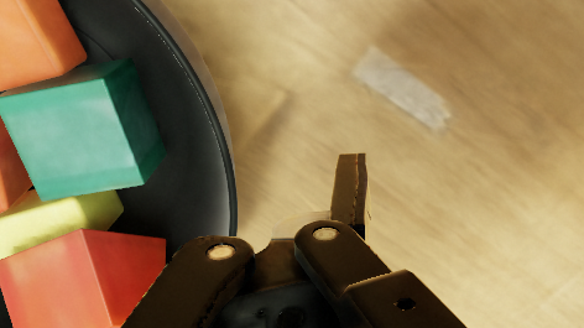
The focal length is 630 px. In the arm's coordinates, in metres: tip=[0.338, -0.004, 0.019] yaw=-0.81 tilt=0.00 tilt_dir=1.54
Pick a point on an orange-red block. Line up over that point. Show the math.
Orange-red block: at (21, 3)
Where the gripper would land: (444, 89)
Offset right in the image ≈ -0.135 m
Offset up in the image ≈ 0.036 m
Image right, in the arm's axes = (cos(yaw), sin(yaw)) = (cos(-0.81), sin(-0.81)) = (0.689, -0.724)
Image up, in the arm's axes = (-sin(yaw), cos(yaw)) = (0.724, 0.689)
Move = offset right × image right + offset up × image up = -0.135 × (0.689, -0.724) + 0.036 × (0.724, 0.689) = (-0.067, 0.123) m
Goal = tip + move = (0.338, -0.004) + (-0.067, 0.123) = (0.271, 0.119) m
Length of the move = √((-0.067)² + 0.123²) = 0.140 m
Lined up before moving (within 0.02 m)? 0.140 ≥ 0.02, so no
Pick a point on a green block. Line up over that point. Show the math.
Green block: at (105, 136)
Where the gripper would land: (444, 89)
Offset right in the image ≈ -0.114 m
Offset up in the image ≈ -0.006 m
Image right, in the arm's axes = (cos(yaw), sin(yaw)) = (cos(-0.81), sin(-0.81)) = (0.689, -0.724)
Image up, in the arm's axes = (-sin(yaw), cos(yaw)) = (0.724, 0.689)
Move = offset right × image right + offset up × image up = -0.114 × (0.689, -0.724) + (-0.006) × (0.724, 0.689) = (-0.083, 0.078) m
Goal = tip + move = (0.338, -0.004) + (-0.083, 0.078) = (0.255, 0.074) m
Length of the move = √((-0.083)² + 0.078²) = 0.114 m
Lined up before moving (within 0.02 m)? 0.114 ≥ 0.02, so no
